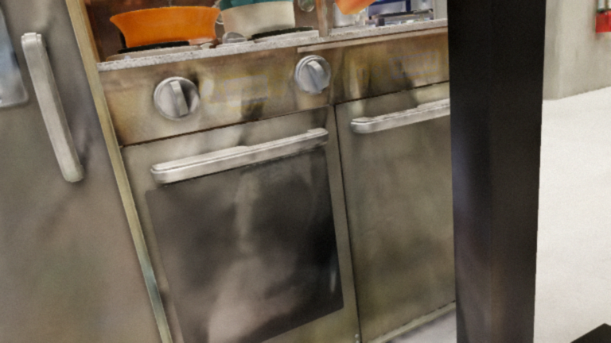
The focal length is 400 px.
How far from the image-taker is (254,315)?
0.622 meters

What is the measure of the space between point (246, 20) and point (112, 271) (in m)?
0.410

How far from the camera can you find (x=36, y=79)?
41.5 cm

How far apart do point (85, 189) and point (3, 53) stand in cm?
16.7

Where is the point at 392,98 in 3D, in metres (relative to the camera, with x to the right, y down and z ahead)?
(0.140, -0.118, 0.647)

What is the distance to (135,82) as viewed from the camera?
48.4cm

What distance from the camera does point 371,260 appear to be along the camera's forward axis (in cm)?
69.7

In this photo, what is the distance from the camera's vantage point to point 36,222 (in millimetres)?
472

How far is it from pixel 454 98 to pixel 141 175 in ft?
1.260

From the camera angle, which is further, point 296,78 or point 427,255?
point 427,255

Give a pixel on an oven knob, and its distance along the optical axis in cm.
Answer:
(177, 105), 48.3 cm

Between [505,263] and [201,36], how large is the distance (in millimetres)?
495

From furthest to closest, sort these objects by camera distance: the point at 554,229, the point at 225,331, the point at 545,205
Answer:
the point at 545,205 → the point at 554,229 → the point at 225,331

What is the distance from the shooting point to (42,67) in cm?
41.6

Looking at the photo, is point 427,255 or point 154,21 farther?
point 427,255

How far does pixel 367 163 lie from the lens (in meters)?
0.652

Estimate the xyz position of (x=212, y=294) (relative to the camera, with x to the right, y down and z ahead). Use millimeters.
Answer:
(-134, 178, 584)

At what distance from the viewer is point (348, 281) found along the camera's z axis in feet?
2.252
